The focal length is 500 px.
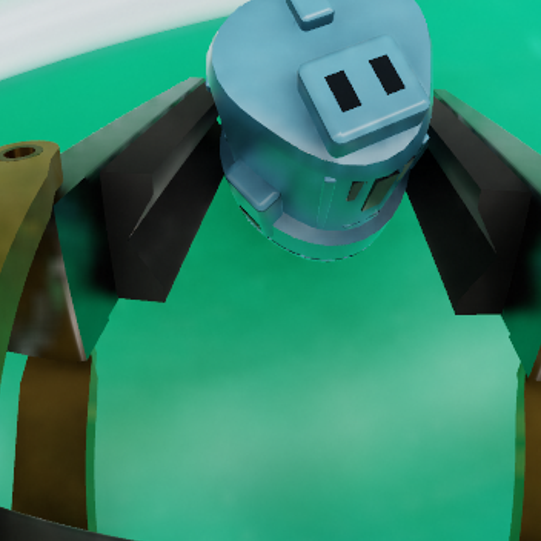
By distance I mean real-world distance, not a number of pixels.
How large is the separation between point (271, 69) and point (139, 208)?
0.027 m

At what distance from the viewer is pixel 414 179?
0.106m

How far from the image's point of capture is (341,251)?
115 mm

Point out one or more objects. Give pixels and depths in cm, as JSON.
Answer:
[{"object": "blue cylinder", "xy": [306, 117], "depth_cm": 6.7}]

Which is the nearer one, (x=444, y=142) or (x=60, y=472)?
(x=60, y=472)

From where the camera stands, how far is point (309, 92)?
62mm

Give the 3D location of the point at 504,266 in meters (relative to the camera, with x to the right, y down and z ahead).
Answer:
(0.033, 0.000, 0.066)

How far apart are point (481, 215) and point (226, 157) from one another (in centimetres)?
6.4

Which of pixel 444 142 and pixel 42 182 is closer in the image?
pixel 42 182

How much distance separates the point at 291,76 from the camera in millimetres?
68

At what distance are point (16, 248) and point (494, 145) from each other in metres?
0.071

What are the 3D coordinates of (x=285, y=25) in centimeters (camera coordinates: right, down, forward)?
(0.2, -3.7, 6.9)

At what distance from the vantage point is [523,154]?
7.1 centimetres

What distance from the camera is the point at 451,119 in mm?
92

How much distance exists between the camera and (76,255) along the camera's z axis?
0.059m

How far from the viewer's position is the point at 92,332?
0.213ft

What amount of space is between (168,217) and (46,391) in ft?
0.117
